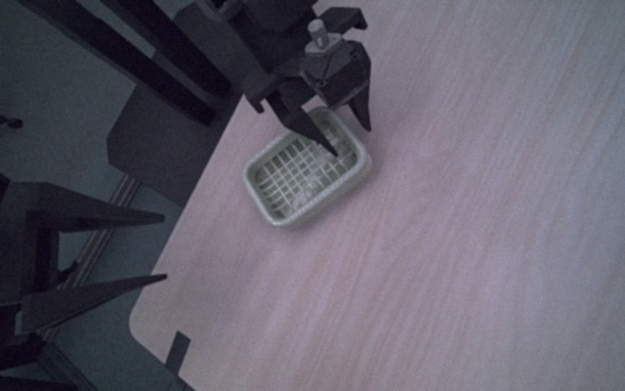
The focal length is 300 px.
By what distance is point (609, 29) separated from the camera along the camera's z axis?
27.3cm

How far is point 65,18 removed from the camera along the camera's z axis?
1.580ft

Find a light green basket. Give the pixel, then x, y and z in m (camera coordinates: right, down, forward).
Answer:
(303,212), at (-0.009, 0.016, 0.285)

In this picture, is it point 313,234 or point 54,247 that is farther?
point 313,234

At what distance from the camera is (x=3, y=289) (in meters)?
0.163

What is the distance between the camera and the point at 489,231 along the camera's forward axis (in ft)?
0.875

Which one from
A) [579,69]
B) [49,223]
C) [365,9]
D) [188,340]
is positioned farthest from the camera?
[365,9]

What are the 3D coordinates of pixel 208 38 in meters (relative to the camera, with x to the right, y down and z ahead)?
(-0.321, -0.484, 0.918)

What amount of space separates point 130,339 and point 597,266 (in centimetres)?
129.0

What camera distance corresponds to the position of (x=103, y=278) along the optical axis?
1154 mm

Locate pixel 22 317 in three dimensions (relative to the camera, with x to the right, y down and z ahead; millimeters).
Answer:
(-158, 66, 163)

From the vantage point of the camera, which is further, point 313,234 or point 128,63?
point 128,63

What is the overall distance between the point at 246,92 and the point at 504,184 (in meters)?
0.240

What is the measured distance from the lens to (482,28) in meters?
0.306

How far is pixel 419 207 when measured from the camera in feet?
0.944

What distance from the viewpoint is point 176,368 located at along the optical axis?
322 mm

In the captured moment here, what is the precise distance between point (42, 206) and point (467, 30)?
39.4 cm

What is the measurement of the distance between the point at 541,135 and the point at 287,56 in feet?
0.782
